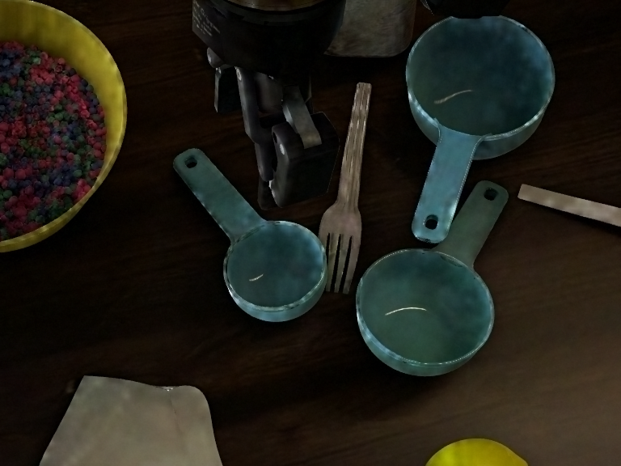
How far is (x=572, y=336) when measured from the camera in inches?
34.81

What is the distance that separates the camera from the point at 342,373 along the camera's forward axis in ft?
2.87

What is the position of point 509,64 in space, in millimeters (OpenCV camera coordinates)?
(129, -109, 947)

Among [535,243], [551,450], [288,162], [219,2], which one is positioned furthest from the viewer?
[535,243]

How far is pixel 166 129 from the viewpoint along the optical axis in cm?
95.1

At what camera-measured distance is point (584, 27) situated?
3.227ft

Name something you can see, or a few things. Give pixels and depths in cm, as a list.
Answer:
- small teal measuring cup [257, 263]: 90.1 cm
- medium measuring cup [399, 300]: 88.8 cm
- yellow bowl [65, 43]: 92.2 cm
- large teal measuring cup [466, 105]: 95.4 cm
- small multicoloured pellets [40, 61]: 93.1 cm

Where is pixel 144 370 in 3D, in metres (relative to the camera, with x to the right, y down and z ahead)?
(-0.100, 0.083, 0.877)

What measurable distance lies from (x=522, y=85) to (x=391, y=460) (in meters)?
0.26

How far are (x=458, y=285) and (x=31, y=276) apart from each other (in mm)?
263

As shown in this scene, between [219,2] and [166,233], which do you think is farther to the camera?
[166,233]

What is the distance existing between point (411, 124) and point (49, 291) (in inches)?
10.04

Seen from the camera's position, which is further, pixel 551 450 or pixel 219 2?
pixel 551 450

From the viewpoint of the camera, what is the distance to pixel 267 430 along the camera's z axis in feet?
2.82

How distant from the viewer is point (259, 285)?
89.8cm

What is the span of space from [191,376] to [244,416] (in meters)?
0.04

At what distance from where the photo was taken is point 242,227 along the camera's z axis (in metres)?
0.89

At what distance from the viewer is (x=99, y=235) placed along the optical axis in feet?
3.01
